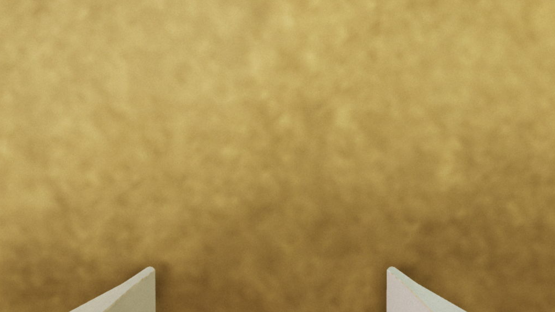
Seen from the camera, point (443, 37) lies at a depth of 135 mm.
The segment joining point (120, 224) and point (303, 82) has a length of 71 mm.
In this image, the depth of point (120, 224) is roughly 137 mm.
